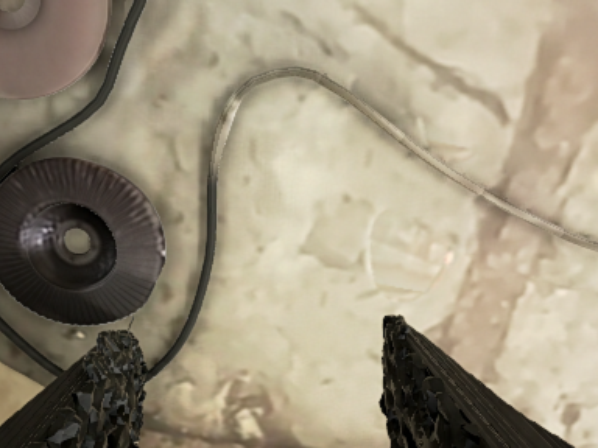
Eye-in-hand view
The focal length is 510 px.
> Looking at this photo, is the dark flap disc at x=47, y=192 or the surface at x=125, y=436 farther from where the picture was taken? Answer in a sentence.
The dark flap disc at x=47, y=192 is more distant.
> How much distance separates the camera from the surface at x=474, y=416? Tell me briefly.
Approximately 6.4 cm.
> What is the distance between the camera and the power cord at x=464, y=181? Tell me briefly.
Estimated at 29.8 cm.
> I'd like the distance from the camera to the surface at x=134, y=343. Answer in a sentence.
The depth is 9.3 cm.
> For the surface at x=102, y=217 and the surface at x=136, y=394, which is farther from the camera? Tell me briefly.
Looks like the surface at x=102, y=217.
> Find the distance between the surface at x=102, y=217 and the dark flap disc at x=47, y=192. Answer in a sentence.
They're about 3.2 cm apart.
